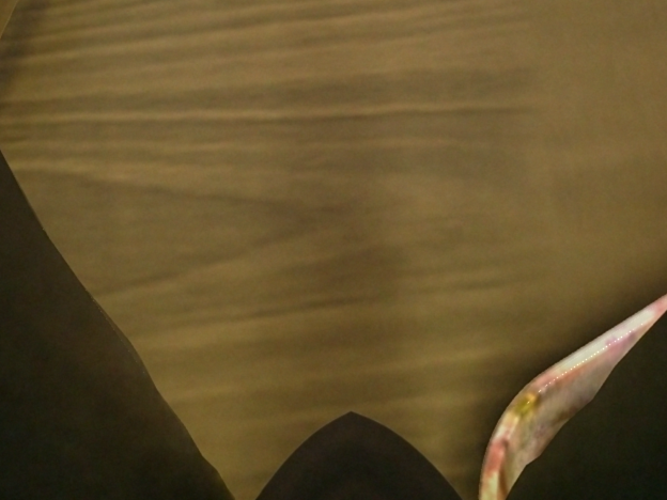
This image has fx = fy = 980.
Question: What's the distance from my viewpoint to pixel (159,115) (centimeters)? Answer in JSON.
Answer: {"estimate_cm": 19.5}

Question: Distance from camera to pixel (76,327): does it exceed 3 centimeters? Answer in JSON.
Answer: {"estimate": true}

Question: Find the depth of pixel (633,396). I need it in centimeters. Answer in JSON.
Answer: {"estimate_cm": 5.4}

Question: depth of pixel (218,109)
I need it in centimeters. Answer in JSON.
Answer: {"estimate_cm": 19.5}

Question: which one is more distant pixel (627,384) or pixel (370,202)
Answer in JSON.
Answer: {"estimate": "pixel (370,202)"}

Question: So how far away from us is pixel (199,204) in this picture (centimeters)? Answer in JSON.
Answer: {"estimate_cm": 18.6}

